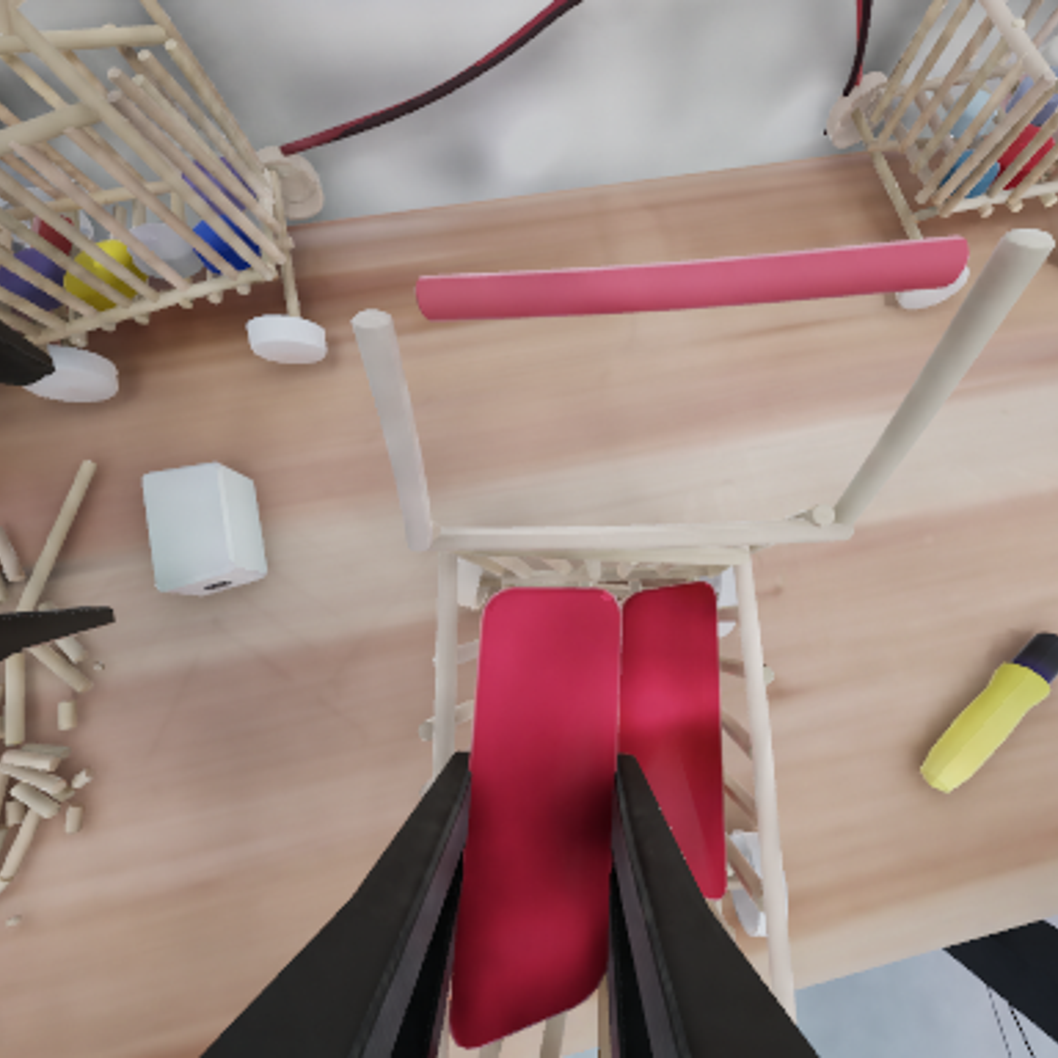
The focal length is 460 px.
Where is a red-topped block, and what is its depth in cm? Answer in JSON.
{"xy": [541, 731], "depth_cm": 8.4}
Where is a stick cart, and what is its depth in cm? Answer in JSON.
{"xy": [753, 849], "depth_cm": 16.8}
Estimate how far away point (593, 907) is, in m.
0.078
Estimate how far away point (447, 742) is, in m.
0.109
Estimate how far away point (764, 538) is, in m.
0.092
